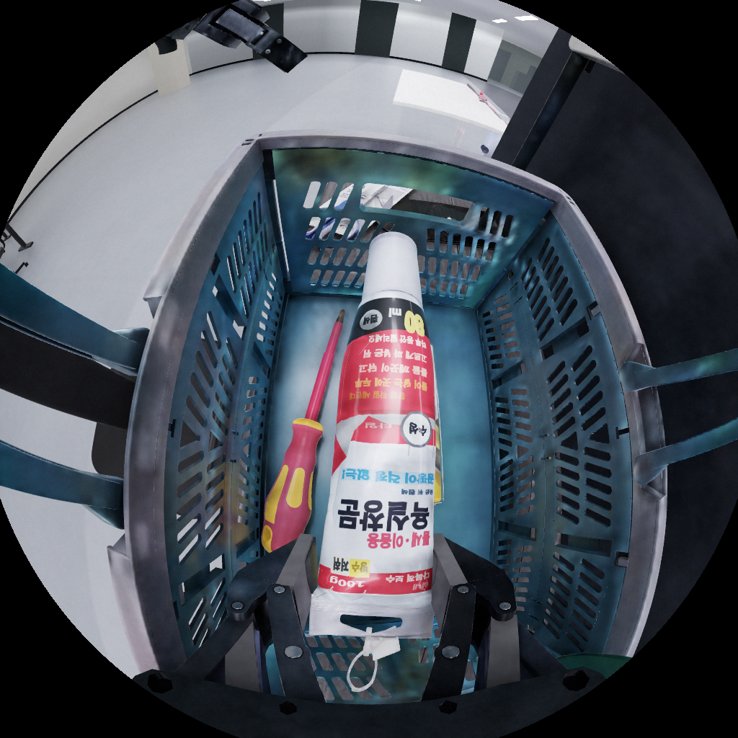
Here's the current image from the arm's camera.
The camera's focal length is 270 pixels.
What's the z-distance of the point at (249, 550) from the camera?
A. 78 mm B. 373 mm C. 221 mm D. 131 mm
D

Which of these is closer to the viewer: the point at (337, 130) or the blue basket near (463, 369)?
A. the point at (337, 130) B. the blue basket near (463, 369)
A

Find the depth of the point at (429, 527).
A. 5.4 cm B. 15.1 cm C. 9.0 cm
C

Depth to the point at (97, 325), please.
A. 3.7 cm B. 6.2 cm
A

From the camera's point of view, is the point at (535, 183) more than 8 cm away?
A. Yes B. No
A

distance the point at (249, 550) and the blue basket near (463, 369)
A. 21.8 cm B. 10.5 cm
A

